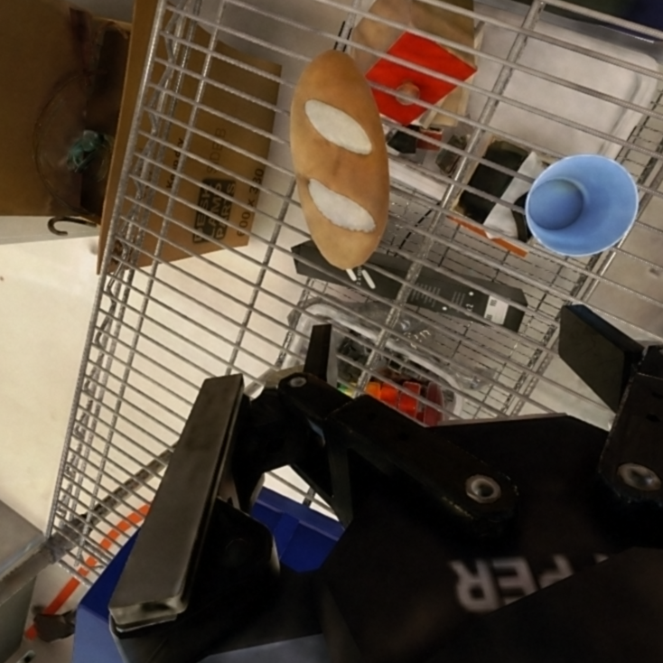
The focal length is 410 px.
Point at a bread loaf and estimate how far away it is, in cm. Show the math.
Pixel: (347, 106)
Endpoints: (322, 52), (358, 266)
Span in pixels = sqrt((358 - 322)^2 + (266 - 52)^2) = 217 px
Real span ≈ 13.9 cm
Distance = focal length * real span / span in pixels = 410 * 13.9 / 217 = 26.3 cm
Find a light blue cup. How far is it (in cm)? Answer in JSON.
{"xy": [564, 210], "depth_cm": 26.6}
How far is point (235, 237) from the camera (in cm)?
108.3
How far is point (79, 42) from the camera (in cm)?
81.1
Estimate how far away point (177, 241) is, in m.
0.882
